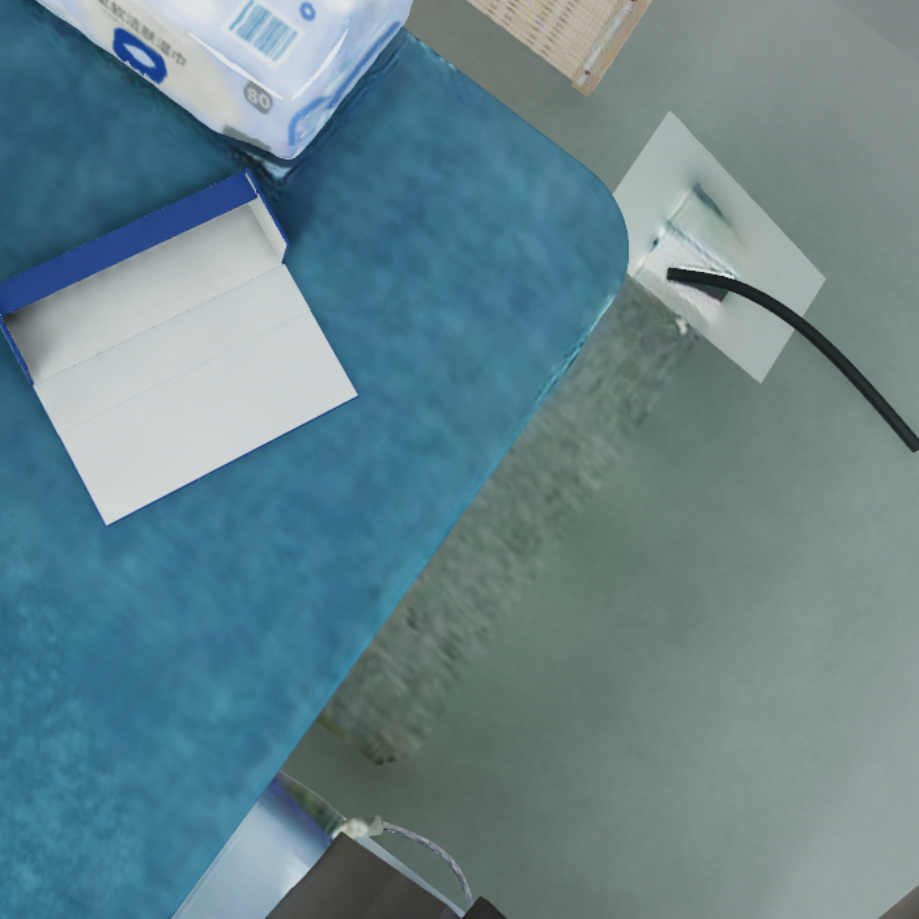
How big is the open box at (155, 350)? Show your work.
Physical span ≈ 15.9 cm
Edge pixels: (43, 409), (293, 279)
Apparent span = √((293 - 43)² + (409 - 279)²) = 282 px
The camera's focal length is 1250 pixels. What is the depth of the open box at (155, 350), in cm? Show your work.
Depth = focal length · physical span / apparent span = 1250 · 15.9 / 282 = 70.5 cm
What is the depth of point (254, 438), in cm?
69.5
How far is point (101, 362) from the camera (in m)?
0.693
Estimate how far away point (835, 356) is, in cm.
156.8
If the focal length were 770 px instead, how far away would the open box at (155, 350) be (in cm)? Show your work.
Depth = focal length · physical span / apparent span = 770 · 15.9 / 282 = 43.4 cm
